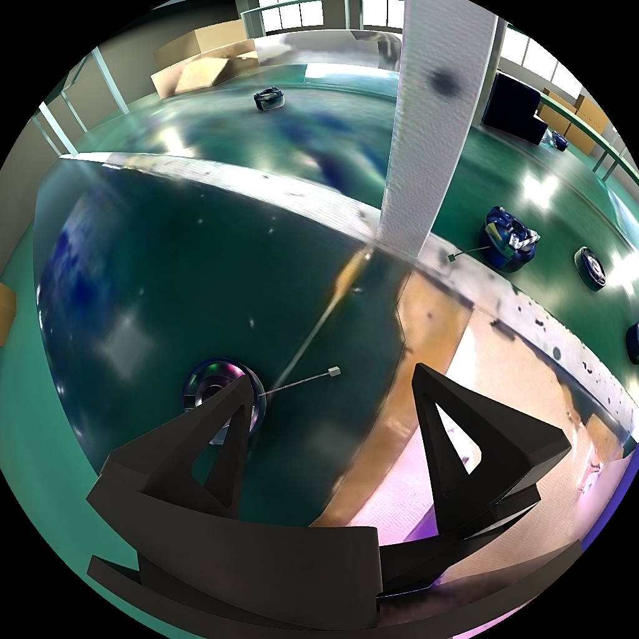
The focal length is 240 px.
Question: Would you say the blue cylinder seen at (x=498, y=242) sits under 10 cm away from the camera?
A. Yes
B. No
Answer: B.

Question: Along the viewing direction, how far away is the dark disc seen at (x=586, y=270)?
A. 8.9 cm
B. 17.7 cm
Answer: B.

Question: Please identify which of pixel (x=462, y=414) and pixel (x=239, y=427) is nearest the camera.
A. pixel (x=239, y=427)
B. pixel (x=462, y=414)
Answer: B.

